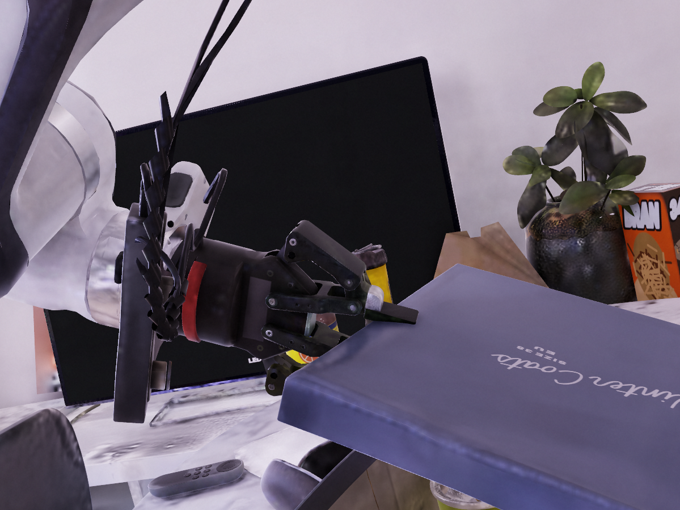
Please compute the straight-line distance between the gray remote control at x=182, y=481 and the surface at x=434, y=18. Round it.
The straight-line distance between the gray remote control at x=182, y=481 and the surface at x=434, y=18 is 1.2 metres.
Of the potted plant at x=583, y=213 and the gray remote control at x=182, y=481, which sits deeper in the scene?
Looking at the potted plant at x=583, y=213 and the gray remote control at x=182, y=481, the one further back is the potted plant.
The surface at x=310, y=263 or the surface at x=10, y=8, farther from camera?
Comparing the surface at x=10, y=8 and the surface at x=310, y=263, the more distant object is the surface at x=310, y=263.
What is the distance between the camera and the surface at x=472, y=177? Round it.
As far as I can tell, the surface at x=472, y=177 is 1.7 metres from the camera.
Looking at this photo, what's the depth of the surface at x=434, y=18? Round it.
Measured from the camera, the surface at x=434, y=18 is 1.6 metres away.
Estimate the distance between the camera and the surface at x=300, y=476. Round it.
The distance between the lens and the surface at x=300, y=476 is 0.6 metres.
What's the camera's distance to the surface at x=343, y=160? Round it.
The camera is separated from the surface at x=343, y=160 by 1.5 metres.
